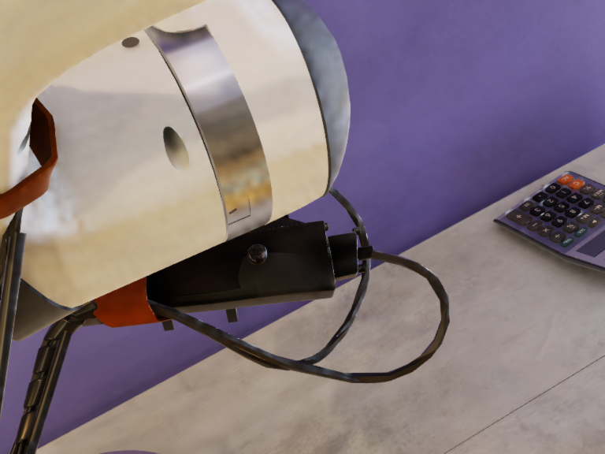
Report the depth value at the desk calculator at (572, 233). Give it in centimetres.

78.8 cm

Judge whether the surface at (116, 383) lies more than 120 cm away from the camera. (Y/N)

N

How far is the surface at (87, 18) from me, looking through this camera, in centimetres?

15.8 cm

Kindly provide the distance between the desk calculator at (572, 233) and the surface at (20, 123). Give it in centimetres.

66.2 cm

What's the camera's distance to the surface at (535, 213), in centimetres?

82.2 cm

How far from the camera would you say the surface at (443, 209) is, in centimetres?

88.9 cm

